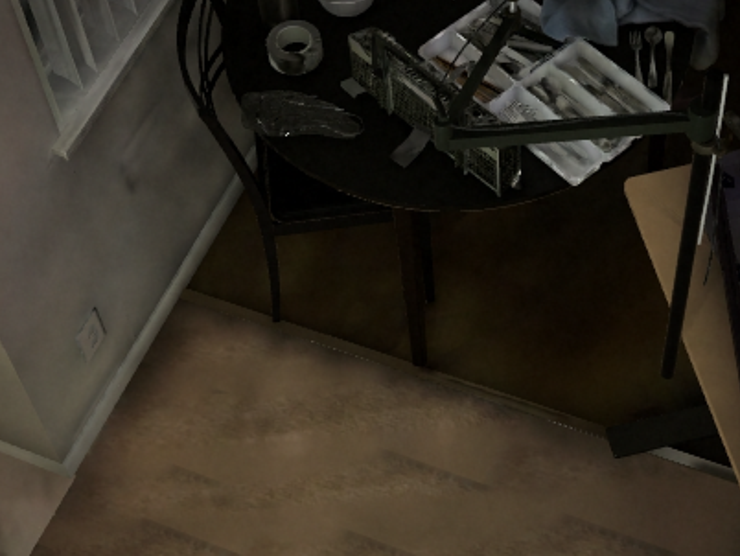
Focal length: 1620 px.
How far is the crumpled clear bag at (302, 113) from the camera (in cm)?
359.5
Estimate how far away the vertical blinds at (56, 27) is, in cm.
335.3
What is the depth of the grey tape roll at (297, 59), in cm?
356.4
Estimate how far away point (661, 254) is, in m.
3.017
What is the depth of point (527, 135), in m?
2.415
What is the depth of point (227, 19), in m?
3.713
